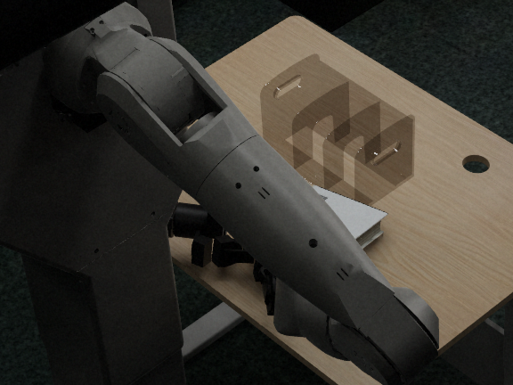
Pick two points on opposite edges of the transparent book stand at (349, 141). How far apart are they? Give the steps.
True span ≈ 29.8 cm
Edge pixels: (263, 86), (409, 179)
Span in pixels = √((409 − 263)² + (179 − 86)²) = 173 px
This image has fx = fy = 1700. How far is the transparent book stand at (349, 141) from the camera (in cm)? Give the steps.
Depth = focal length × true span / span in pixels = 1700 × 29.8 / 173 = 292.8 cm
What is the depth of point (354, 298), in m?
2.04
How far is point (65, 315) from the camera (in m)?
2.58
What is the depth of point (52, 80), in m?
2.17
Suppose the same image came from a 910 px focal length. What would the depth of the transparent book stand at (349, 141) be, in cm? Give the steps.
Depth = focal length × true span / span in pixels = 910 × 29.8 / 173 = 156.8 cm
